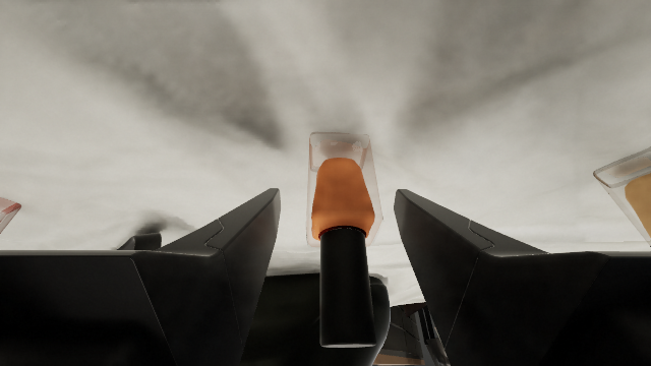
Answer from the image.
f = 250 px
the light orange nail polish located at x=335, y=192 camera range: 9.1 cm
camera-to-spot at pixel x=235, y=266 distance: 6.4 cm
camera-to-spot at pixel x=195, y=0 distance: 7.3 cm
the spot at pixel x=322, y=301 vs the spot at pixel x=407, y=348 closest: the spot at pixel x=322, y=301
